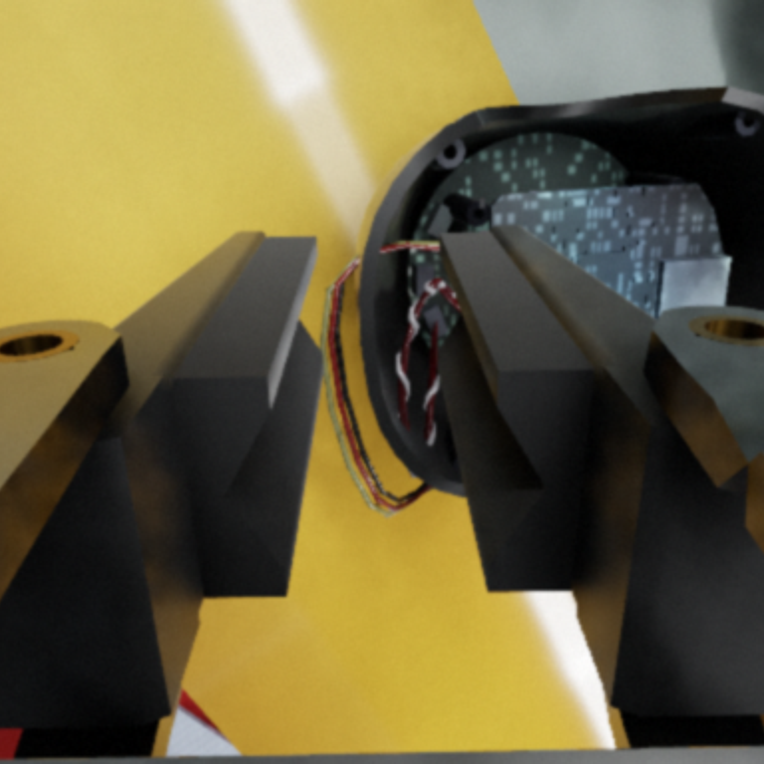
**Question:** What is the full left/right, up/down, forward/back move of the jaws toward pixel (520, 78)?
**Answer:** Should be 3.2 cm to the right, 3.2 cm up and 6.8 cm forward.

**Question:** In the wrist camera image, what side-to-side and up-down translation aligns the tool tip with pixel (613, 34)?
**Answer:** 5.3 cm to the right and 4.1 cm up in the gripper frame.

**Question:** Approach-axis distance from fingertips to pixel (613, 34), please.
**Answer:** 7.4 cm forward.

